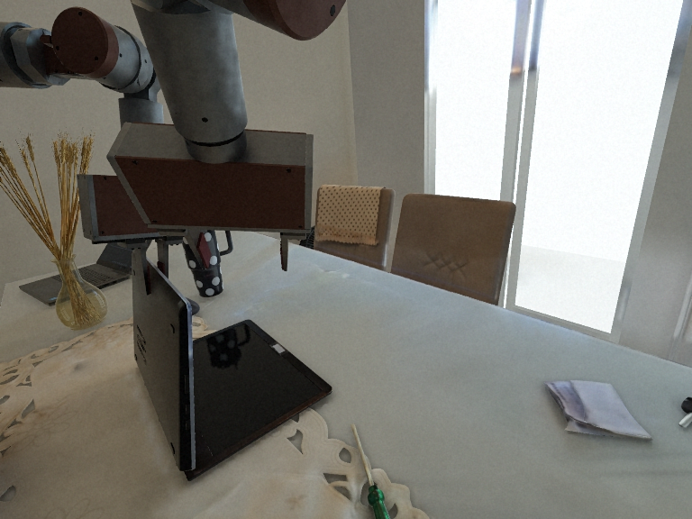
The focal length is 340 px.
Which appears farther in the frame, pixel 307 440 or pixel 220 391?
pixel 220 391

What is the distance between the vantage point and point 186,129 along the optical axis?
9.13 inches

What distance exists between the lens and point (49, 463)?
0.48m

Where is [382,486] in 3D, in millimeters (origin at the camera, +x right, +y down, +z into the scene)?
(44, 274, 412)

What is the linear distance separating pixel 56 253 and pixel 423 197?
1.07 meters

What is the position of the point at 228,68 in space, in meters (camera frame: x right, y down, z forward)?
(-0.073, -0.118, 0.210)

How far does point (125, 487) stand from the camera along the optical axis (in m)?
0.44

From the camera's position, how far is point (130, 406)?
0.58 m

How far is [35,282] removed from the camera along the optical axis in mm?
1173

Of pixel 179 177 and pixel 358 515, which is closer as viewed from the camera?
pixel 179 177

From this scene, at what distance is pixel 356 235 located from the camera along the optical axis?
1481 millimetres

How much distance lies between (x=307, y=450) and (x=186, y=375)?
7.74 inches

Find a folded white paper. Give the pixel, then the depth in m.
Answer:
(581, 397), 0.506 m

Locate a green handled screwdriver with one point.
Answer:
[377, 495]

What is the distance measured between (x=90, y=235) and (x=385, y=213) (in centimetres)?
103.7

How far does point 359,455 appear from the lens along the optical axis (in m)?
0.46

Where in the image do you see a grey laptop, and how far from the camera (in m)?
(237,389), 0.589 m

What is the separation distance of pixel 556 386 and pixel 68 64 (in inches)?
30.69

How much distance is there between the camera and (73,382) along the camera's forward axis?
2.135 feet

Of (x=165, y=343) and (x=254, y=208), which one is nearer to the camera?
(x=254, y=208)

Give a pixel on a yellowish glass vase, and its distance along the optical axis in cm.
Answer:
(91, 304), 83.8 cm
